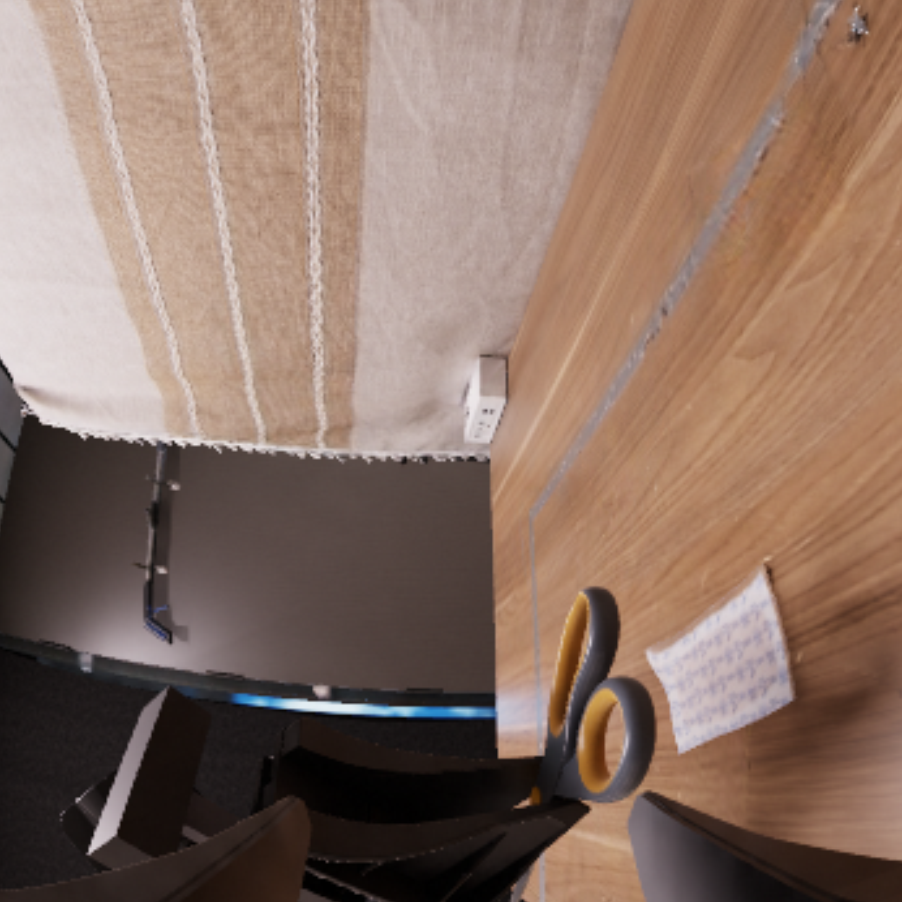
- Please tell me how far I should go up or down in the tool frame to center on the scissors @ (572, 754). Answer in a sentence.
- For the arm to point straight at the scissors @ (572, 754), its up/down shift in the gripper frame is 9.8 centimeters down.
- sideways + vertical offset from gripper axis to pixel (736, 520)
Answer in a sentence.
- Aligning the claw with pixel (736, 520) in the end effector's frame takes 14.8 centimeters to the right and 6.1 centimeters down.
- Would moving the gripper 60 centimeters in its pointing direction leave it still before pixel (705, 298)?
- no
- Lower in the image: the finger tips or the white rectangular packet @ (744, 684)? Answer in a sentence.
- In the image, the finger tips appear lower than the white rectangular packet @ (744, 684).
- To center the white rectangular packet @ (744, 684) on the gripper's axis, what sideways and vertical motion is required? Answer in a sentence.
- To line the gripper up with the white rectangular packet @ (744, 684) in its own frame, it should move 14.4 centimeters to the right and 12.3 centimeters down.
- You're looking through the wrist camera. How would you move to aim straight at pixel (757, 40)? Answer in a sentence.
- Move the gripper 16.9 centimeters to the right and 19.4 centimeters up.
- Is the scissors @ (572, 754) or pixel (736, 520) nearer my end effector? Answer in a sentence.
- The scissors @ (572, 754) — that one's closer.
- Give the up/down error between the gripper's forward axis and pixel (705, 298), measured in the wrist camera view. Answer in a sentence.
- Shift 3.9 centimeters up to line up.
